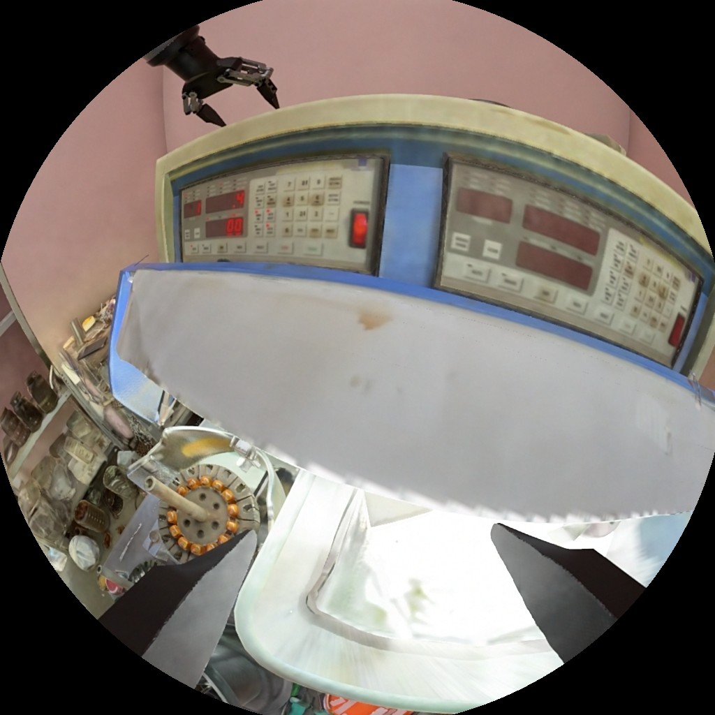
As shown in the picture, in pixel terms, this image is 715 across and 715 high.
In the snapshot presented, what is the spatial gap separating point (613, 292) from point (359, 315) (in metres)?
0.191

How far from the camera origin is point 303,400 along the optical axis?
0.312 ft

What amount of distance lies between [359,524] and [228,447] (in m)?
0.201

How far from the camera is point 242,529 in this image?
0.183 m

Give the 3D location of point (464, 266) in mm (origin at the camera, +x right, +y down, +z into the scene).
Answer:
(74, -63, 158)

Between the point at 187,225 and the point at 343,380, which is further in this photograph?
the point at 187,225

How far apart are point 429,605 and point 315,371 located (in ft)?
0.458

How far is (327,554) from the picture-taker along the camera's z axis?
136 millimetres

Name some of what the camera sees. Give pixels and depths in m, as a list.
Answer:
- wound stator (207, 513): 0.187 m

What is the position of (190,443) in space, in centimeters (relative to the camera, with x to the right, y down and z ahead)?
(-19.2, 9.9, 23.9)

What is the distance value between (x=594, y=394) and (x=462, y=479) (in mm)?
74

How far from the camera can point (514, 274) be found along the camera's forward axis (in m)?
0.147

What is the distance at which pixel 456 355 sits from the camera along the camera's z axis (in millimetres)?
97

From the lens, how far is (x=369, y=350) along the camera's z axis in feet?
0.339

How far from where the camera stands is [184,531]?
16.8 centimetres

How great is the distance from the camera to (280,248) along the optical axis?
0.662 ft

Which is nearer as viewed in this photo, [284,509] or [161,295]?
[284,509]

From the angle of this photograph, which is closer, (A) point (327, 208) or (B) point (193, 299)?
(B) point (193, 299)
